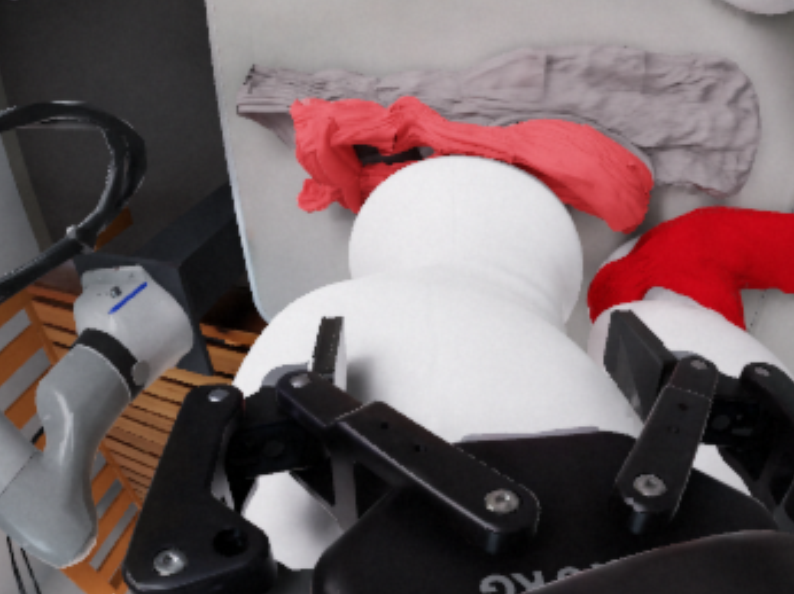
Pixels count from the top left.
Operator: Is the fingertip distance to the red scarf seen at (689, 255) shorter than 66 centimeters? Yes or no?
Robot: Yes
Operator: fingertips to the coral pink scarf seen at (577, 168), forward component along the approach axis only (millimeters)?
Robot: About 189 millimeters
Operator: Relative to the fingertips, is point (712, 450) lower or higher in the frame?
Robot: Lower
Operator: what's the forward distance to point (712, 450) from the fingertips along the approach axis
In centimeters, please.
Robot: About 4.2 centimeters
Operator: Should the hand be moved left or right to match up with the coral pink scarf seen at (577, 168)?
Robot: Right
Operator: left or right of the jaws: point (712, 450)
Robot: Right
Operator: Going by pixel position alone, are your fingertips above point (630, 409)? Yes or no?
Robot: Yes
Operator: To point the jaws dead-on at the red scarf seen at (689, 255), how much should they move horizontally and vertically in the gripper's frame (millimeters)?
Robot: 230 millimeters to the right and 41 millimeters down
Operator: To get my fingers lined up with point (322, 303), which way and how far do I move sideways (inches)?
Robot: 2.3 inches to the left
